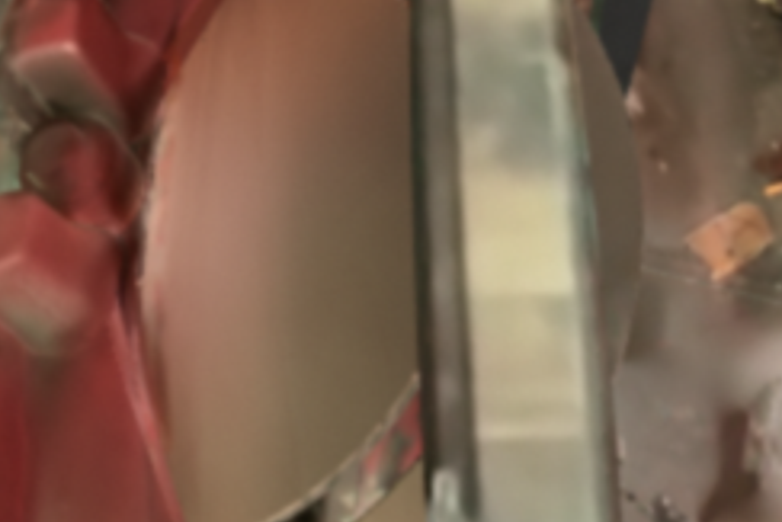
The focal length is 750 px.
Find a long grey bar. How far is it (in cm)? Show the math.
Position in the image: (549, 344)
Edge pixels: (410, 147), (586, 136)
Apparent span = √((586 - 410)² + (147 - 136)²) = 176 px
Physical span ≈ 3.5 cm
Distance = focal length × physical span / apparent span = 750 × 3.5 / 176 = 14.9 cm
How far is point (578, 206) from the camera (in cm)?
14.1
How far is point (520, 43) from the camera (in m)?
0.148
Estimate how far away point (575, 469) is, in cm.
13.2
